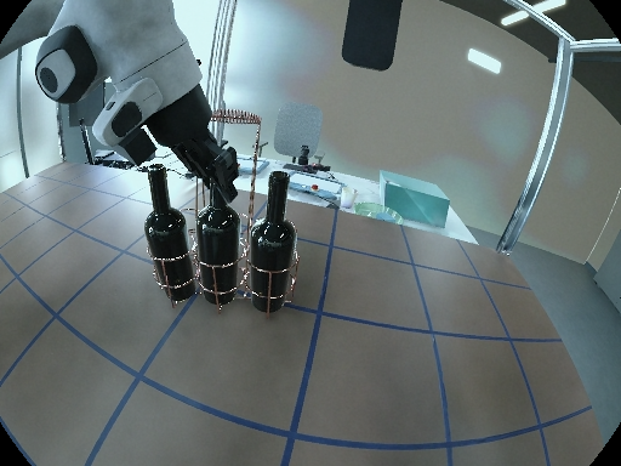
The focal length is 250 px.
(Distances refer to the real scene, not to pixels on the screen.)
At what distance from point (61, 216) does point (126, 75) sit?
787 mm

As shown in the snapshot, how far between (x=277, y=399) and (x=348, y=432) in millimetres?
113

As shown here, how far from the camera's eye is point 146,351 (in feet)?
1.022

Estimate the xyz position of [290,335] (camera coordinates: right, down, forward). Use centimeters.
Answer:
(-3.4, 17.6, 40.6)

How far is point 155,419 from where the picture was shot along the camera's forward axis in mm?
226

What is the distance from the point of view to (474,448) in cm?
22.7

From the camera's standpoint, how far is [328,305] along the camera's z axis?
1.583ft

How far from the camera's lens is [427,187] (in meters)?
1.128

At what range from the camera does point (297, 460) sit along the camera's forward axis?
0.738 ft

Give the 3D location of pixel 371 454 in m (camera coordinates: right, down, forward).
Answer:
(0.083, 0.299, 0.238)

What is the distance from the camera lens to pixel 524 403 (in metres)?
0.281

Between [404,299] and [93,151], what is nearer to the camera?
[404,299]

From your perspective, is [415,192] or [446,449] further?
[415,192]

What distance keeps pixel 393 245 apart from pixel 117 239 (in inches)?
30.91

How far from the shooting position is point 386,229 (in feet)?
2.640

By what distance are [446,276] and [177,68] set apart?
28.85 inches

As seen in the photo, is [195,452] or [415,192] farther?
[415,192]
